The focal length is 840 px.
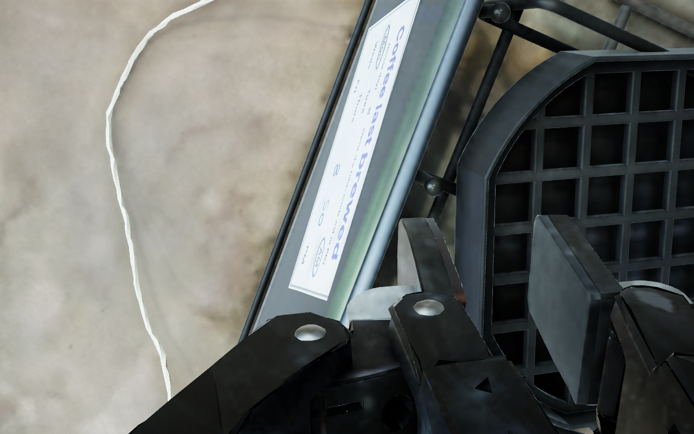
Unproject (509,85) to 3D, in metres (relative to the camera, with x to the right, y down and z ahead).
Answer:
(0.064, -0.052, 0.329)

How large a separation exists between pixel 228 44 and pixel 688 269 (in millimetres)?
173

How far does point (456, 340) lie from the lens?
117 mm

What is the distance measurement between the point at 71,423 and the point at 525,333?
18.2 cm

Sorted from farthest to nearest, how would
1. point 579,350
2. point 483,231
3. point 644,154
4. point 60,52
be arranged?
1. point 60,52
2. point 644,154
3. point 483,231
4. point 579,350

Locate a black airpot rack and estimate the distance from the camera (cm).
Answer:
(377, 150), 23.5 cm

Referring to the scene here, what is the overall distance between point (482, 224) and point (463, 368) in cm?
11.7

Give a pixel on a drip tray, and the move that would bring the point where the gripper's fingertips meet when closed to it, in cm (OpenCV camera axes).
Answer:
[478,170], offset (0.7, -2.1, 4.2)

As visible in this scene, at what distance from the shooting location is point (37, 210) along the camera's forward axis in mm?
299

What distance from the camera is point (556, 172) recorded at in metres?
0.222

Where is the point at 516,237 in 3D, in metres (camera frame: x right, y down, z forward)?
(0.048, 0.006, 0.238)

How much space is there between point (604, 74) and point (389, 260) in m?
0.129

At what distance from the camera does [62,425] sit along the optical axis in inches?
12.50

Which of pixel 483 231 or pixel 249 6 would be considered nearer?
pixel 483 231

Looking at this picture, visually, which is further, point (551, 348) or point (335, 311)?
point (335, 311)

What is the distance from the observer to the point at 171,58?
298 mm

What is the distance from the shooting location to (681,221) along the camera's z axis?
25.1 centimetres

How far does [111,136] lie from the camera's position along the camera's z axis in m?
0.299

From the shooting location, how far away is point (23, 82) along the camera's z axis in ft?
0.946
